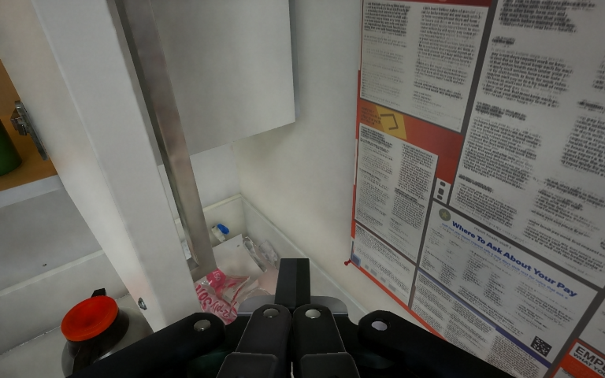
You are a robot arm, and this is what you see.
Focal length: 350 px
which way in the cam pic up or down so the jaws face the point at (156, 302) Answer: down
How far are you from the point at (304, 9)? Measure from the fingertips. (Unit: mm) Just the number. Answer: 447
Is the point at (206, 50) inside 200 millimetres of the manipulator's finger tips? Answer: No
How far away along the pointing direction is the point at (156, 302) from the gripper fingertips? (Unit: mm) Just the number. Answer: 11
Am I to the right of the point at (156, 302), meaning I should slide left? Answer: Yes
